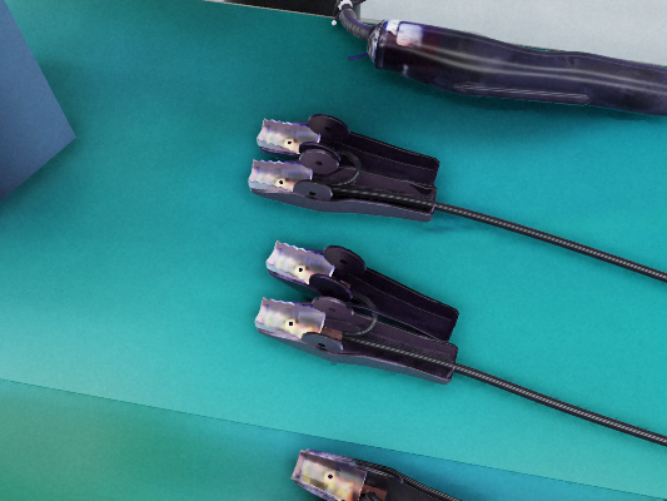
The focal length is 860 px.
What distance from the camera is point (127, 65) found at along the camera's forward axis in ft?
1.969

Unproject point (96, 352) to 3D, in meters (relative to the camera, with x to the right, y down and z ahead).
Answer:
(-0.140, 0.061, 0.508)

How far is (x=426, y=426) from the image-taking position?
1.592 feet

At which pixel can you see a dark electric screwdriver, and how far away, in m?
[403,53], 0.558 m

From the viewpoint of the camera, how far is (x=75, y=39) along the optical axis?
2.006 ft

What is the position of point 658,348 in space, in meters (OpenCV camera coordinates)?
(0.189, 0.057, 0.502)

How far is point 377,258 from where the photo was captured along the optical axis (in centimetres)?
53.1

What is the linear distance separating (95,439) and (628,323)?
317 millimetres

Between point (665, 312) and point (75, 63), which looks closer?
point (665, 312)

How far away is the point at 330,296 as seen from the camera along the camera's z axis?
504 mm

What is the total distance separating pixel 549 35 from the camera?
1544mm

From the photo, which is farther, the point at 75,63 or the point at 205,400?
the point at 75,63

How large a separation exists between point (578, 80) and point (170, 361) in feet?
1.017

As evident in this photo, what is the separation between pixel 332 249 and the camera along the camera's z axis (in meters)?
0.499

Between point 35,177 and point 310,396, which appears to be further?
point 35,177

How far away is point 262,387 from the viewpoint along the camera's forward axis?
19.57 inches

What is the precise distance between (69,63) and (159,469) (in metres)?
0.295

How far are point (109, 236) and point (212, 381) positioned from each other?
11.9 cm

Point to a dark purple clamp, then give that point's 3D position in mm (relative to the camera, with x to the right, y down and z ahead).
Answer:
[381, 180], at (30, -44, 541)
